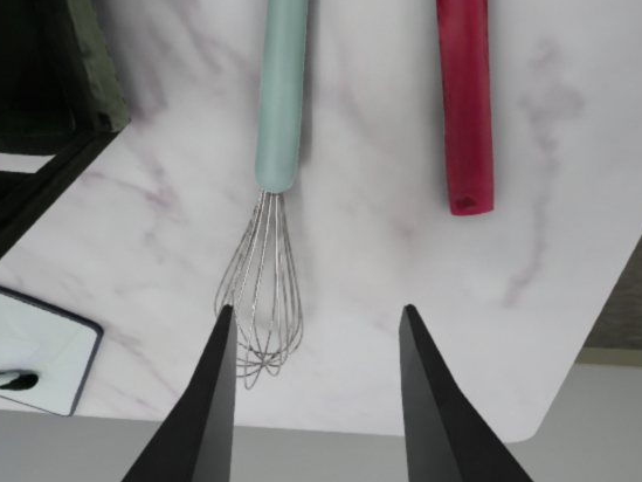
**Question:** need distance the utensil at 471,68 to the whisk at 284,19
[millimeters] Digits only.
**Answer:** 80

**Question:** Check whether the spot at 223,54 lies at a greater depth than the whisk at 284,19.
**Answer:** yes

**Question:** Please determine how far apart the spot at 8,279 and the spot at 536,308 are. [millimeters] Digits only.
**Answer:** 406

**Question:** whats closer to the camera the spot at 202,400 or the spot at 593,68
**Answer:** spot at 202,400

**Question:** which one is more distant the spot at 536,308 or the utensil at 471,68
**Answer:** spot at 536,308

**Question:** Going by depth from the camera, is the spot at 8,279 the nearer one relative to the spot at 163,57?
**Answer:** no

